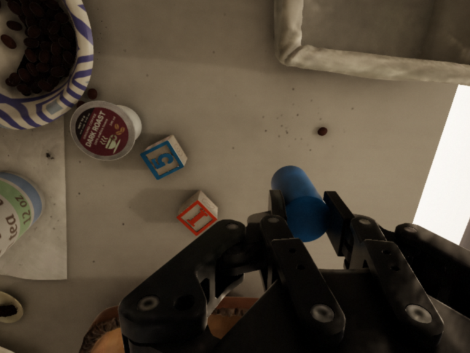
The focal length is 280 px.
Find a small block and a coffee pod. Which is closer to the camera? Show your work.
Small block: pixel (168, 156), depth ≈ 25.9 cm
Coffee pod: pixel (94, 135), depth ≈ 22.9 cm
Comparison: 22.9 < 25.9
Closer to the camera: coffee pod
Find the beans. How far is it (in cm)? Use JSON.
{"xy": [42, 26], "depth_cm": 22.5}
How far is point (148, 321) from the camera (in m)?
0.072
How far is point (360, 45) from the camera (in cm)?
27.0
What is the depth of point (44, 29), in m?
0.226
